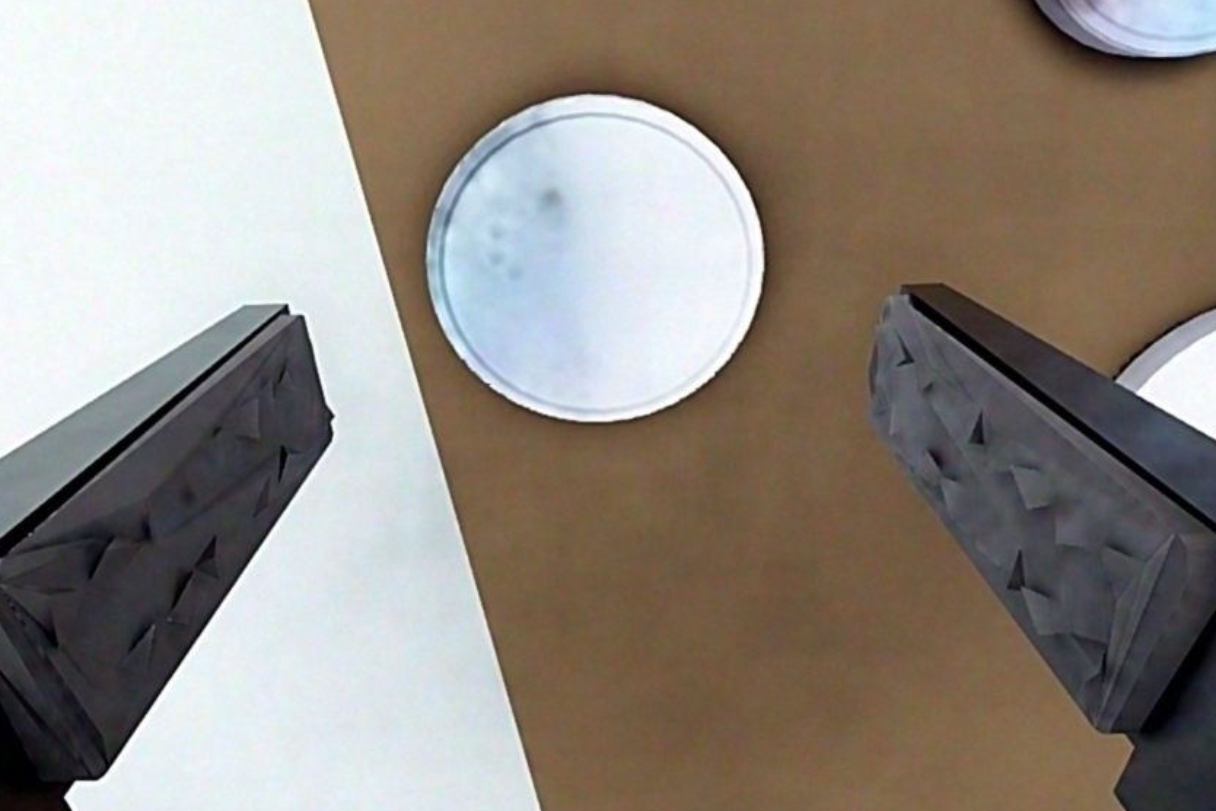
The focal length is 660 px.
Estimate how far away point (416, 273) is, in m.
0.10
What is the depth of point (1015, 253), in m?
0.10
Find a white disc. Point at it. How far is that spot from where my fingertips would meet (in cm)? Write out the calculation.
Where the fingertips would meet: pixel (599, 367), depth ≈ 7.0 cm
White disc: pixel (627, 267), depth ≈ 9.7 cm
Forward = object depth - fingertip depth = 9.7 - 7.0 = 2.7 cm
Right of the fingertips ≈ 0.3 cm
Down from the fingertips ≈ -1.5 cm
Distance = sqrt(forward^2 + right^2 + down^2) = sqrt(2.7^2 + 0.3^2 + (-1.5)^2) = 3.1 cm
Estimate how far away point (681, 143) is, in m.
0.09
